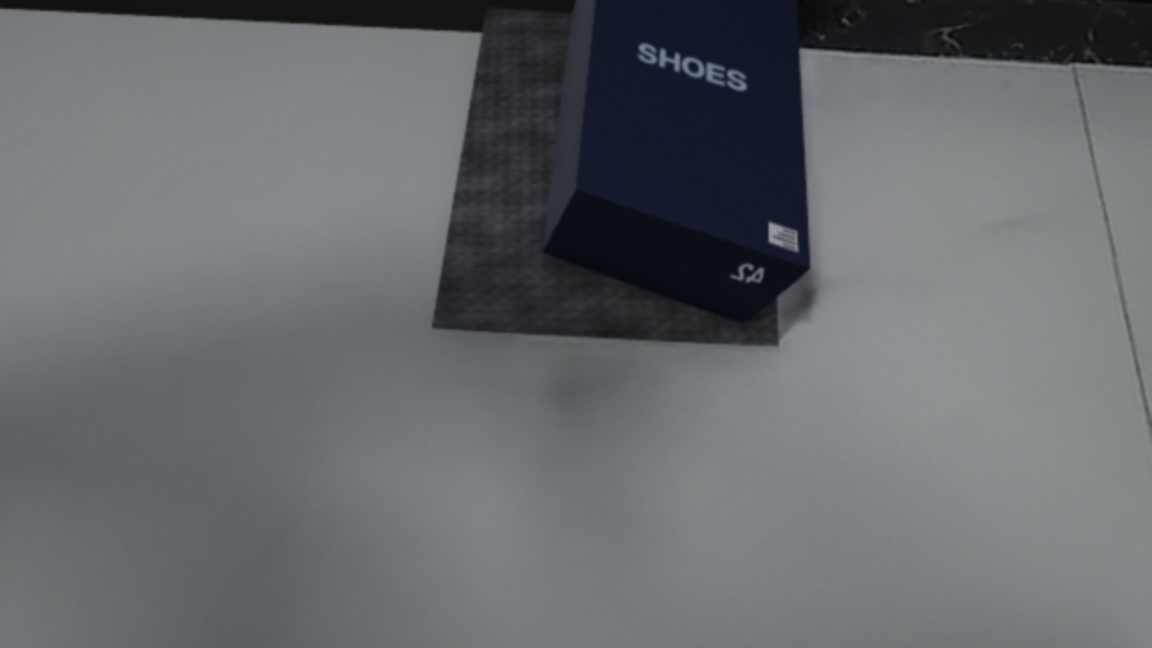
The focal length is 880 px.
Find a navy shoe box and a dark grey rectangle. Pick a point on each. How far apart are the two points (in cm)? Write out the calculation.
Navy shoe box: at (630, 180), depth ≈ 68.5 cm
Dark grey rectangle: at (481, 294), depth ≈ 76.4 cm
Offset across the image ≈ 15.2 cm
Depth offset = 76.4 - 68.5 = 7.9 cm
Straight-line distance = √(offset across the image² + depth offset²) = √(15.2² + 7.9²) = 17.1 cm
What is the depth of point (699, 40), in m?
0.759
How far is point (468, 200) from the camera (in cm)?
81.3
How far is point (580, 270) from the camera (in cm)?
77.5
